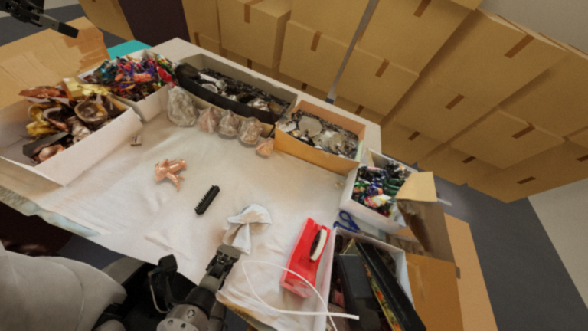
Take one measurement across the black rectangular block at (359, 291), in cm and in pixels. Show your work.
Actual size ≈ 7.6 cm
Edges: (342, 295), (370, 290)
Size in the image = √((370 − 342)² + (295 − 290)²) = 28 px
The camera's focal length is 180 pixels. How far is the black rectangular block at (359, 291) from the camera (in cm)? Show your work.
Depth = focal length × actual size ÷ size in the image = 180 × 7.6 ÷ 28 = 48.9 cm
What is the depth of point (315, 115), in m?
0.85
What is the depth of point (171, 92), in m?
0.71
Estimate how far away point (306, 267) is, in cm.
49.5
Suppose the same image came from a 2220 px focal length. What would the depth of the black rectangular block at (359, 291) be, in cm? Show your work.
Depth = focal length × actual size ÷ size in the image = 2220 × 7.6 ÷ 28 = 602.6 cm
